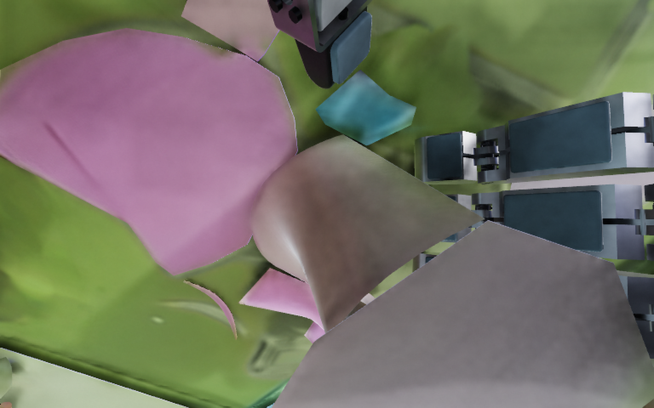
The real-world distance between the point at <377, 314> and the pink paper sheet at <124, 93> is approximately 15 centimetres.
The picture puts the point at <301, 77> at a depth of 13 centimetres.
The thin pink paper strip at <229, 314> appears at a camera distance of 18 centimetres.
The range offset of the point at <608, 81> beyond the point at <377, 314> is 11 centimetres.
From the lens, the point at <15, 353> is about 16 centimetres away.
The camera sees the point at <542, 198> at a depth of 10 centimetres.
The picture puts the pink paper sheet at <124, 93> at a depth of 12 centimetres.
